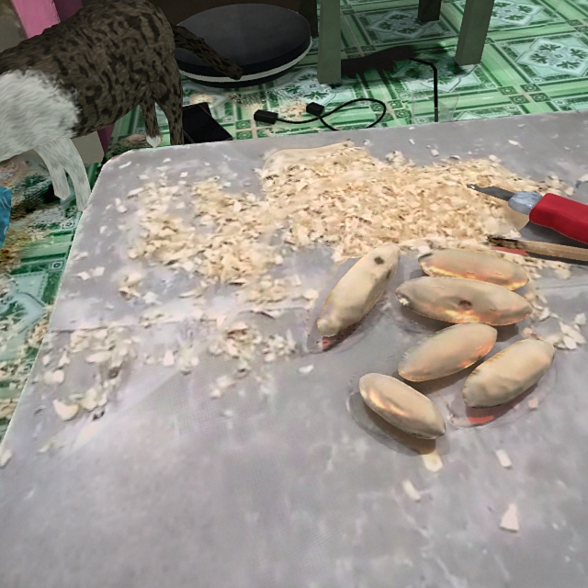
depth of the red utility knife at column 565, row 209
Answer:
39.1 cm
Give me the range from the camera to pixel column 395, row 148.
Answer:
50.3 cm
Of the two, pixel column 131, row 209 and pixel column 220, row 580, which one is farther back?
Answer:
pixel column 131, row 209
Seen from the camera, which is farther off, pixel column 382, row 234 or pixel column 191, row 337?
Answer:
pixel column 382, row 234
What's the depth to pixel column 231, row 331?
Answer:
36.1 cm
